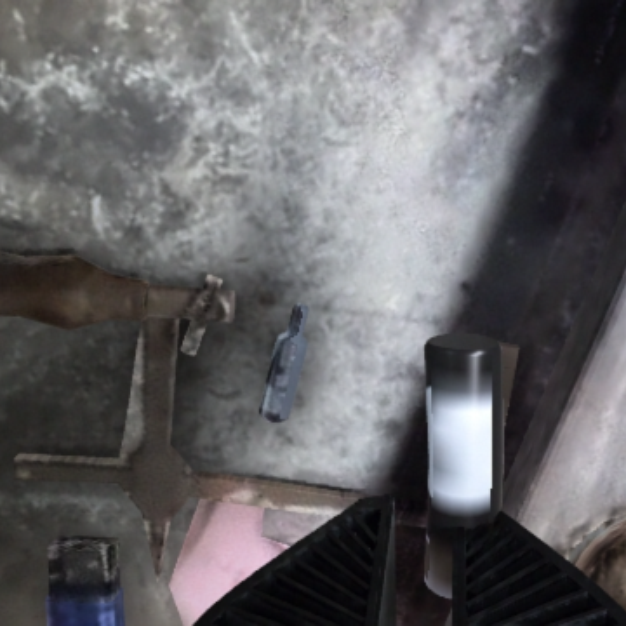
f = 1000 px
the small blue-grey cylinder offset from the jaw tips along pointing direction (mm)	150
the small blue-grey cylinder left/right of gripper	left
